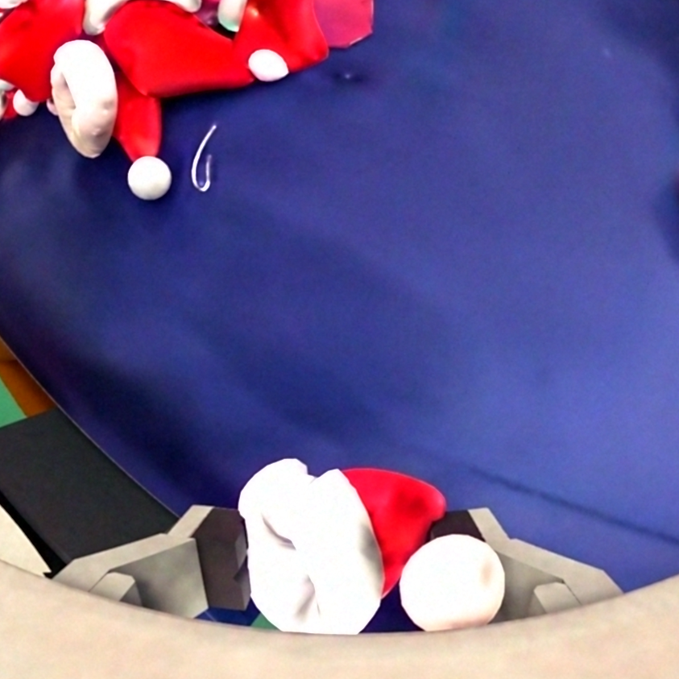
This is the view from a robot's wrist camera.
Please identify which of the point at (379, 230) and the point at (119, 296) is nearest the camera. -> the point at (379, 230)
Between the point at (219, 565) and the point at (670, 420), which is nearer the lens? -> the point at (219, 565)
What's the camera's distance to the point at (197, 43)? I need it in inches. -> approx. 4.1 inches
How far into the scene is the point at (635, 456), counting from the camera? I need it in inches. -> approx. 4.4 inches
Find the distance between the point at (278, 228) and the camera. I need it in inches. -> approx. 4.9 inches
